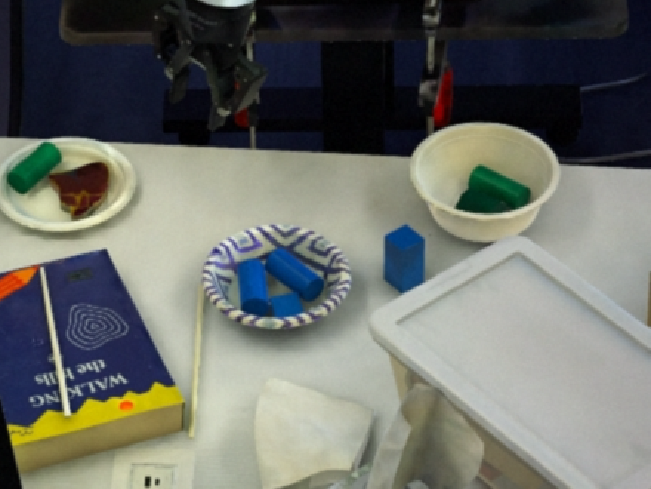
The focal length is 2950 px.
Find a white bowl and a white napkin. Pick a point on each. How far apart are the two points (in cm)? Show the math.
White bowl: at (469, 147), depth ≈ 312.4 cm
White napkin: at (326, 442), depth ≈ 281.1 cm
Offset across the image ≈ 33.1 cm
Depth offset = 312.4 - 281.1 = 31.3 cm
Distance = √(offset across the image² + depth offset²) = √(33.1² + 31.3²) = 45.6 cm
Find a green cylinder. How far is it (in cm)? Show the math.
Pixel: (25, 181)
Edges: (12, 188), (56, 148)
Apparent span = √((56 - 12)² + (188 - 148)²) = 59 px
True span ≈ 6.6 cm
Distance = focal length · true span / apparent span = 2950 · 6.6 / 59 = 330.0 cm
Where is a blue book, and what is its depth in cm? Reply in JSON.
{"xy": [99, 388], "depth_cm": 287.3}
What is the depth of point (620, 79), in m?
4.451
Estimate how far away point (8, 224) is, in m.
3.135
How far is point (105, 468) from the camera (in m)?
2.848
